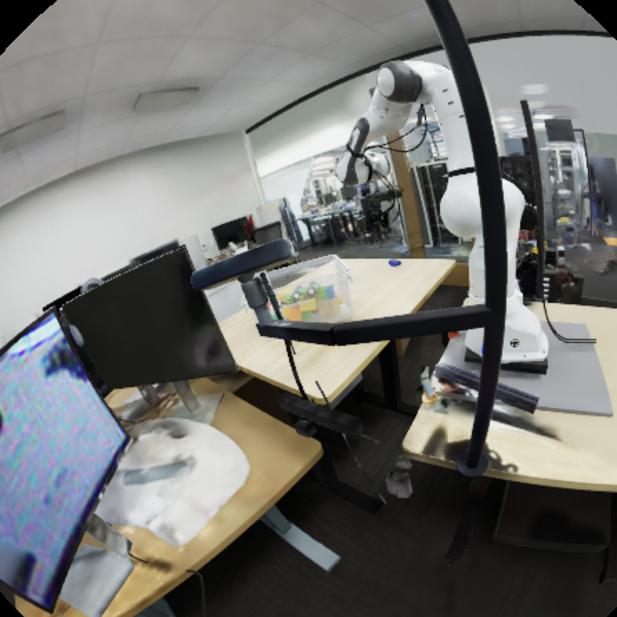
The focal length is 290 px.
Distance from the point at (281, 526) to the point at (450, 266) (meters)? Number only. 1.296
How far does the point at (450, 266) lie from the point of view of this shot (meters)? Number only. 1.037
Depth of the point at (594, 422) from the viewer (meters)? Number only. 0.329
distance camera the point at (144, 278)
(in meters) Number only. 0.615
